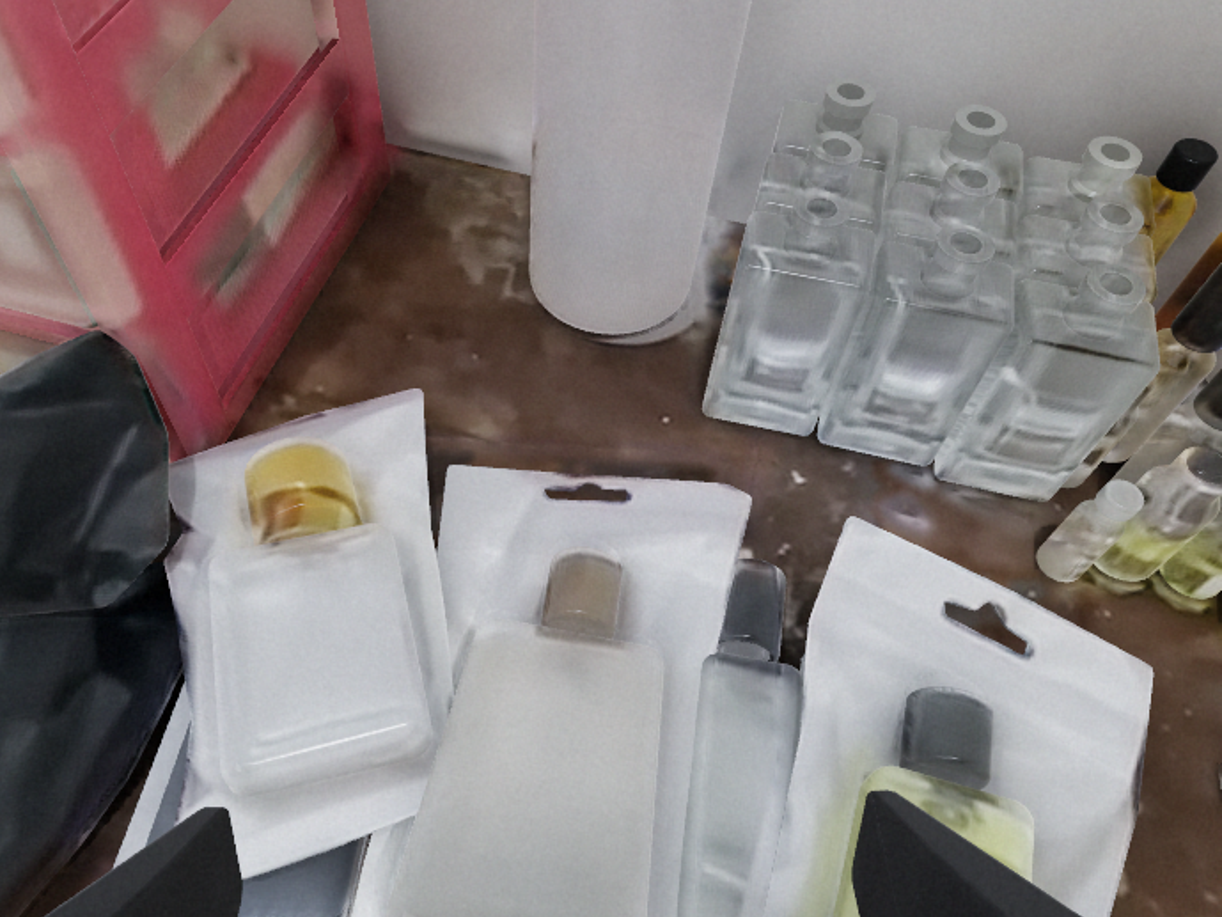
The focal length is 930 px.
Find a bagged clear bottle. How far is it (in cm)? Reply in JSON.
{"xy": [316, 696], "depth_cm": 19.8}
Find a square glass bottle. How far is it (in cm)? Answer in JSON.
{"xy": [1026, 412], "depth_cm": 25.4}
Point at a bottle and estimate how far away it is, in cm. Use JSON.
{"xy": [758, 708], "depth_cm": 21.0}
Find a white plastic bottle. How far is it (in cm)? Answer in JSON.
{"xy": [635, 57], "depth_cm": 23.3}
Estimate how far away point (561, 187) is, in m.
0.274
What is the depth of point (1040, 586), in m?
0.269
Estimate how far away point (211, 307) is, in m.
0.277
